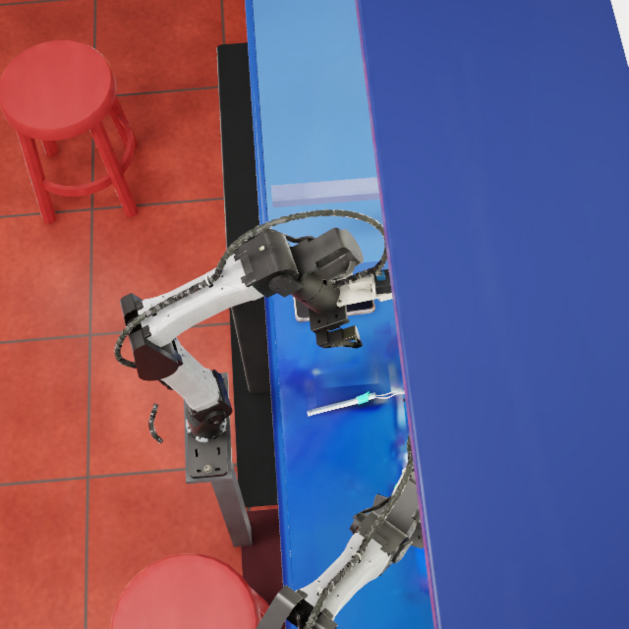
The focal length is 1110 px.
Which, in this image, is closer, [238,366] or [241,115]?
[241,115]

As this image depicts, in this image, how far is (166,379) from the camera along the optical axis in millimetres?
1774

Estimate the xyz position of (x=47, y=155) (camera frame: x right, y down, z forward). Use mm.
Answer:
(-780, -464, 3235)

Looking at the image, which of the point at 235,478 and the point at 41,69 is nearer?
the point at 235,478

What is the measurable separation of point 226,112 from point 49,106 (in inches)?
18.85

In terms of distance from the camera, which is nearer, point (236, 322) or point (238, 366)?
point (236, 322)

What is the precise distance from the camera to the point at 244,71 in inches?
105.22

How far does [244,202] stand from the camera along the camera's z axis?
8.202 feet

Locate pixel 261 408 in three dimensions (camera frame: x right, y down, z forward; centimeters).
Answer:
(-13.5, 24.2, 284.8)

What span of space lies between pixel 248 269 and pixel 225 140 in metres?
1.06

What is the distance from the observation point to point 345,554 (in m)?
1.61

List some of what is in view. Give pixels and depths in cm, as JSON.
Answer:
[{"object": "metal tube", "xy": [357, 401], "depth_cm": 204.5}, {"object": "stool", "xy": [33, 100], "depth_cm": 277.4}]

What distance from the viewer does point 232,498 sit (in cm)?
235.8

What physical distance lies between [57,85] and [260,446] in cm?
104.9

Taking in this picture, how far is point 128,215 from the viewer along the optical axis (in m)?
3.12

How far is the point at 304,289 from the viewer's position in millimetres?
1645

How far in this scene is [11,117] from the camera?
275.8 centimetres

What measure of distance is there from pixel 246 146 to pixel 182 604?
3.418 feet
